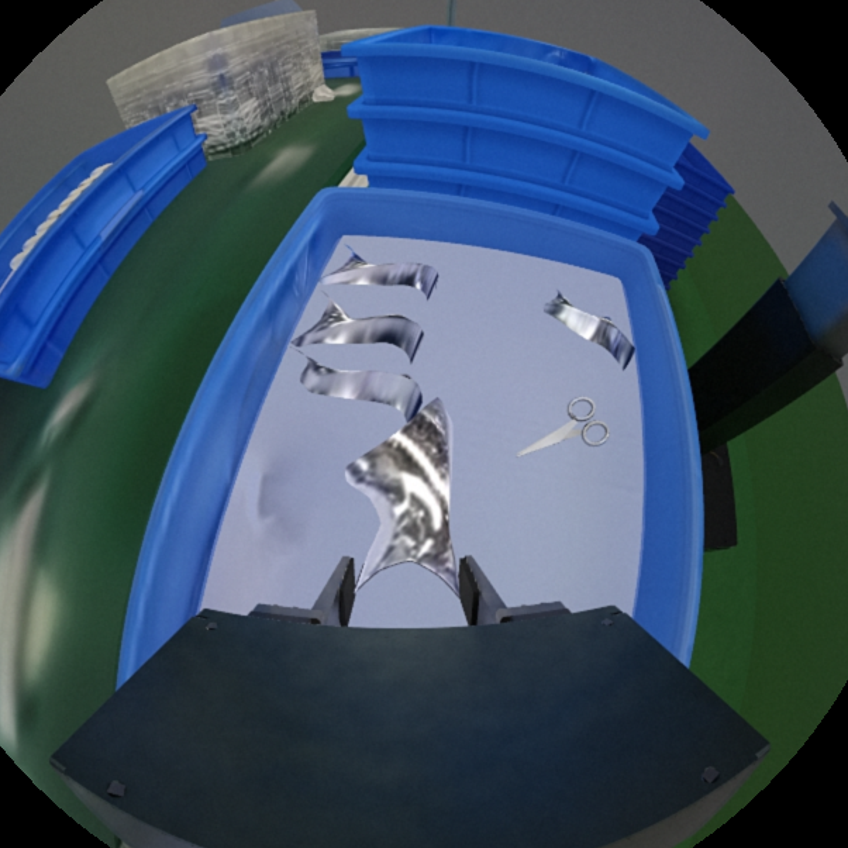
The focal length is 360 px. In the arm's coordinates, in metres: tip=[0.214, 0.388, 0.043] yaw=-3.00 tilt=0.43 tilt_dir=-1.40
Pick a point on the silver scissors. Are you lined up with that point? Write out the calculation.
Silver scissors: at (554, 438)
Going straight down, the gripper lands at: (407, 575)
Error right in the picture: about 0.116 m
Error up in the picture: about 0.098 m
Picture right, in the arm's axes = (cos(yaw), sin(yaw)) = (cos(-3.00), sin(-3.00)) = (-0.990, -0.141)
Picture up, in the arm's axes = (-sin(yaw), cos(yaw)) = (0.141, -0.990)
Move = error right * picture right + error up * picture up = 0.116 * (-0.990, -0.141) + 0.098 * (0.141, -0.990) = (-0.101, -0.113) m
New position = tip + move = (0.214, 0.388) + (-0.101, -0.113) = (0.113, 0.275) m
Distance to move = sqrt((-0.101)^2 + (-0.113)^2) = 0.152 m
Lined up (within 0.02 m)? 0.152 >= 0.02, so no
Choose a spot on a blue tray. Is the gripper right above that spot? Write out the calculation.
Blue tray: at (669, 407)
Going straight down, the gripper lands at: (407, 575)
Error right in the picture: about 0.222 m
Error up in the picture: about 0.112 m
Picture right, in the arm's axes = (cos(yaw), sin(yaw)) = (cos(-3.00), sin(-3.00)) = (-0.990, -0.141)
Picture up, in the arm's axes = (-sin(yaw), cos(yaw)) = (0.141, -0.990)
Move = error right * picture right + error up * picture up = 0.222 * (-0.990, -0.141) + 0.112 * (0.141, -0.990) = (-0.204, -0.142) m
New position = tip + move = (0.214, 0.388) + (-0.204, -0.142) = (0.010, 0.246) m
Distance to move = sqrt((-0.204)^2 + (-0.142)^2) = 0.249 m
Lined up (within 0.02 m)? 0.249 >= 0.02, so no
